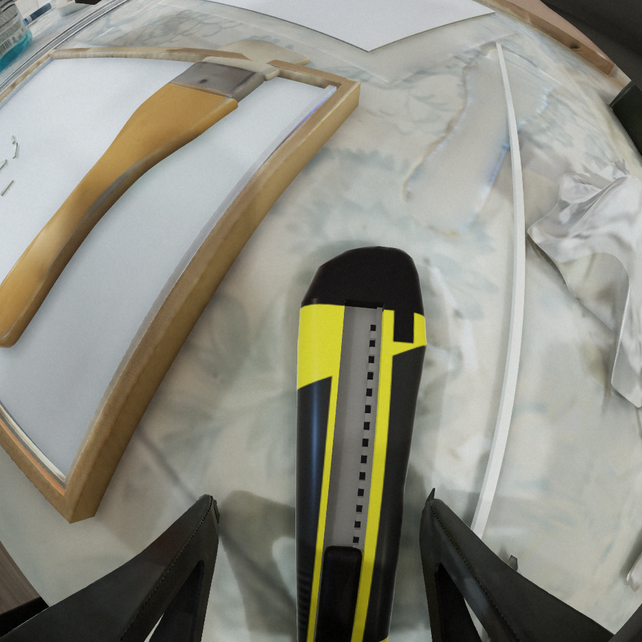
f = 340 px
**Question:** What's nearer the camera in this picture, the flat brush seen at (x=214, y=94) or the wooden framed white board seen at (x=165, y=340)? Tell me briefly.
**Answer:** That's the wooden framed white board.

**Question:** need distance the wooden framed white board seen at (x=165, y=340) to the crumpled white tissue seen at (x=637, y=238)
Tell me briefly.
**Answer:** Around 16 centimetres.

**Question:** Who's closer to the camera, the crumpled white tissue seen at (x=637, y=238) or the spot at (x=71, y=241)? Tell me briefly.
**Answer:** The crumpled white tissue seen at (x=637, y=238), I think.

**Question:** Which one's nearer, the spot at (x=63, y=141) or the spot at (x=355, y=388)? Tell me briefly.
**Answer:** The spot at (x=355, y=388) is the nearer one.

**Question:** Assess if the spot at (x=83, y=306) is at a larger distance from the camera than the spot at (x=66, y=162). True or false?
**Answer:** False.

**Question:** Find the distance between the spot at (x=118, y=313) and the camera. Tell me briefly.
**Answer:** About 10 centimetres.

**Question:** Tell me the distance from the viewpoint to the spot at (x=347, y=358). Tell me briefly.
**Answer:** Around 10 centimetres.

